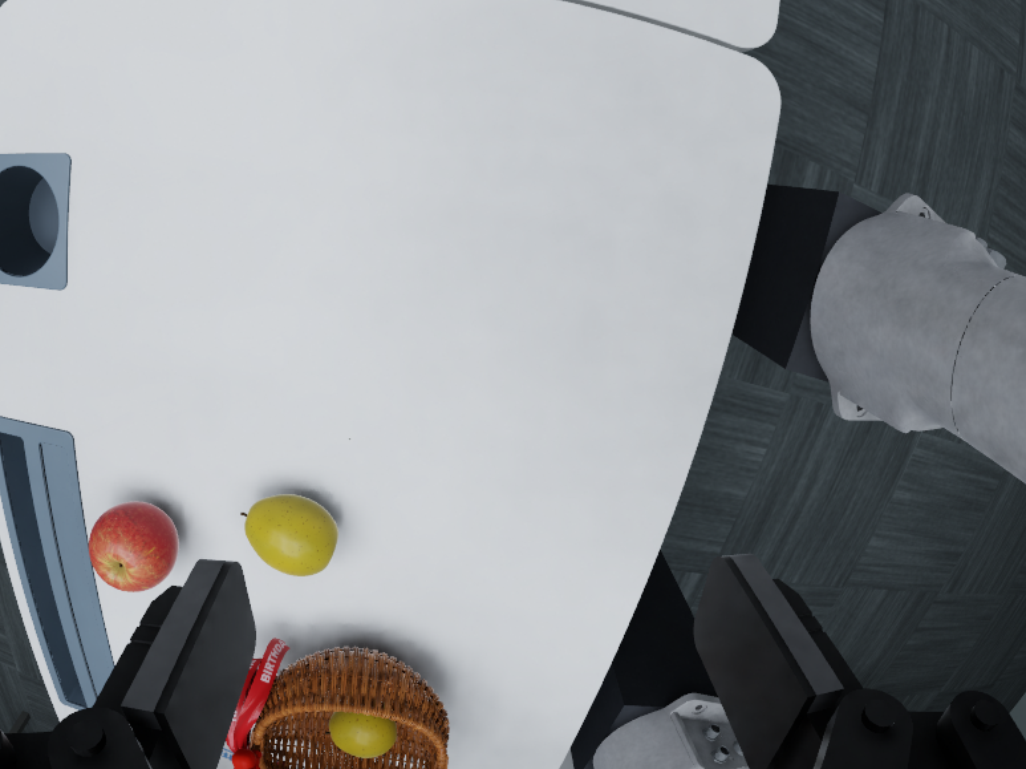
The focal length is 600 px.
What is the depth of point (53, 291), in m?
0.383
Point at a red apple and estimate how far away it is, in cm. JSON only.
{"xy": [136, 547], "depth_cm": 38.8}
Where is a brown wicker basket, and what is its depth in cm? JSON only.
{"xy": [324, 682], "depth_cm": 41.3}
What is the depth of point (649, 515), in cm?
44.4
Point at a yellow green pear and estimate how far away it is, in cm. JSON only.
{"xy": [309, 541], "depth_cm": 39.5}
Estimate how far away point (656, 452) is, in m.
0.425
